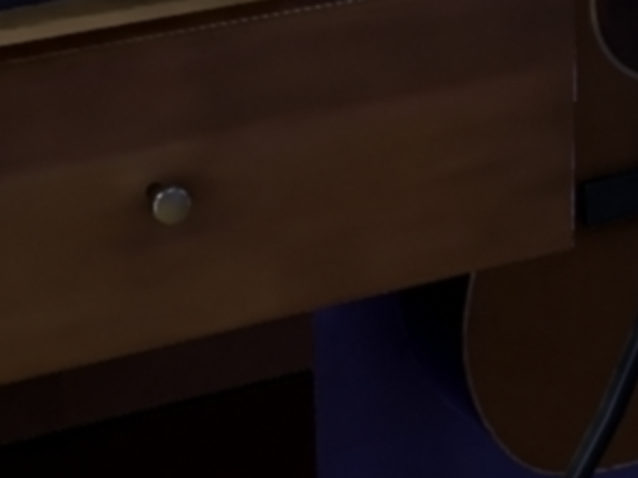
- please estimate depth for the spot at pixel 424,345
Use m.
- 1.68 meters.
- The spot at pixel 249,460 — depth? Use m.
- 1.25 meters.
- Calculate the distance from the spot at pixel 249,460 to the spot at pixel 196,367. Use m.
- 0.07 meters.
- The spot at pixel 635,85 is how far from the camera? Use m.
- 1.61 meters.
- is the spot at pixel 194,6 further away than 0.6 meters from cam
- Yep.
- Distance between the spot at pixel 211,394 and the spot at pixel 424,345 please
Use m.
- 0.47 meters.
